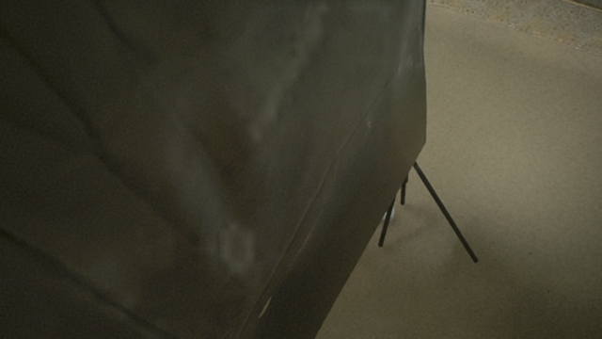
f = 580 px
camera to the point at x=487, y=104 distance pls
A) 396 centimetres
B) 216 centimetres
B
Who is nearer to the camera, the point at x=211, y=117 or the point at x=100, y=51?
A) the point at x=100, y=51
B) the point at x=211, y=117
A
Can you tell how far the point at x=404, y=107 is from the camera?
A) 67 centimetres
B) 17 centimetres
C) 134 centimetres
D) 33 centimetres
C
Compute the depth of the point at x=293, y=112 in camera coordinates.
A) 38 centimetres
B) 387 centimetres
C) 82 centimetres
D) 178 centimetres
C
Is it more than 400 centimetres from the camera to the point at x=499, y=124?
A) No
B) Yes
A
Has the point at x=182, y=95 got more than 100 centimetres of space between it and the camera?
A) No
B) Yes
A
